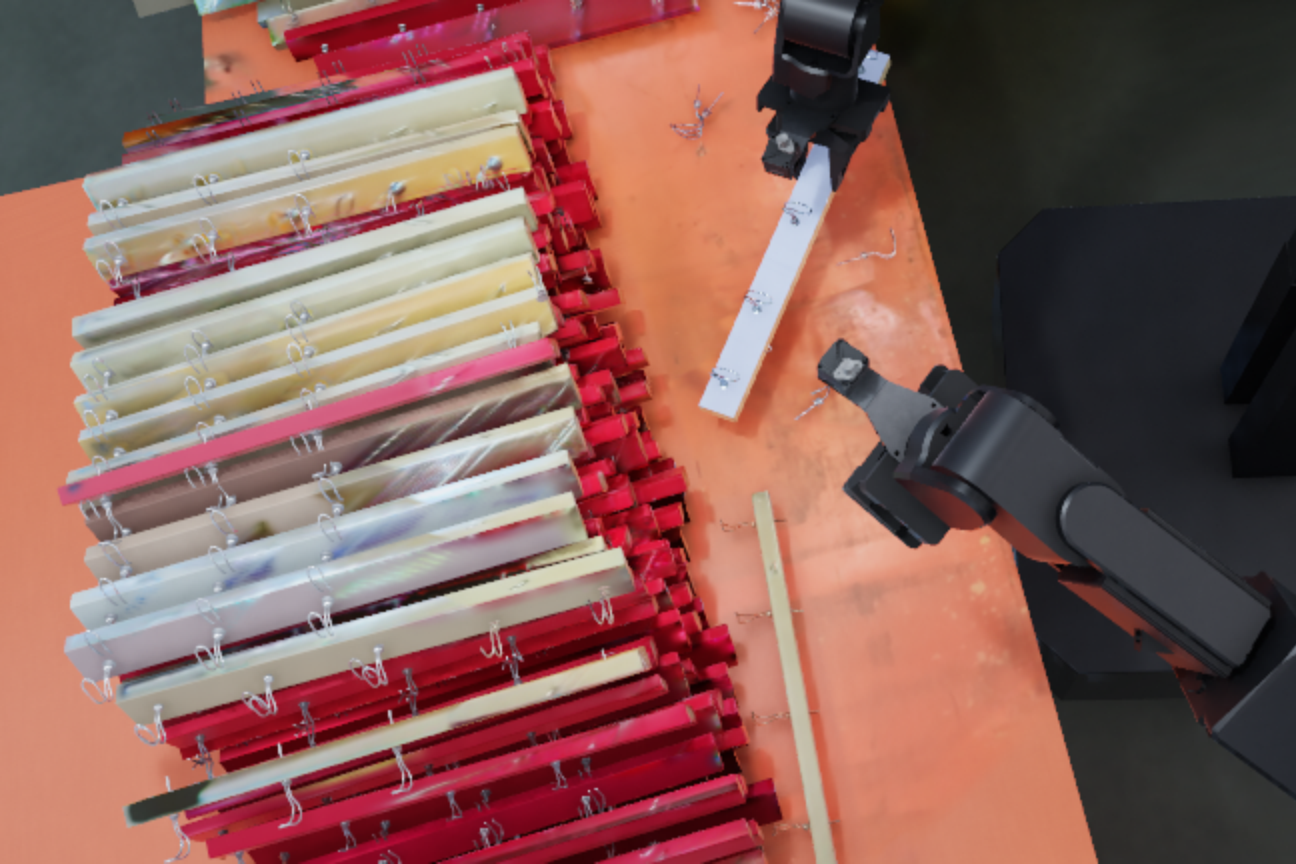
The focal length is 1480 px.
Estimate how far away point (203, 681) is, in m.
1.06
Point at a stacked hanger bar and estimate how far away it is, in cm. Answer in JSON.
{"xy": [317, 791], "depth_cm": 111.0}
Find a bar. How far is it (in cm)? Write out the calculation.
Location: (195, 691)
Edge pixels: (132, 719), (633, 581)
Size in pixels = √((633 - 132)² + (719 - 581)²) = 520 px
Real size ≈ 37.9 cm
Depth = focal length × real size / size in pixels = 1480 × 37.9 / 520 = 107.9 cm
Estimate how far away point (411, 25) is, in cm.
150.6
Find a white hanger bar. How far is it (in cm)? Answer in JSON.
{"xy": [773, 295], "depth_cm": 131.8}
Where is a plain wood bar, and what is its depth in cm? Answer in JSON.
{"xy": [819, 825], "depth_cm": 118.4}
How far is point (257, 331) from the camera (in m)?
1.18
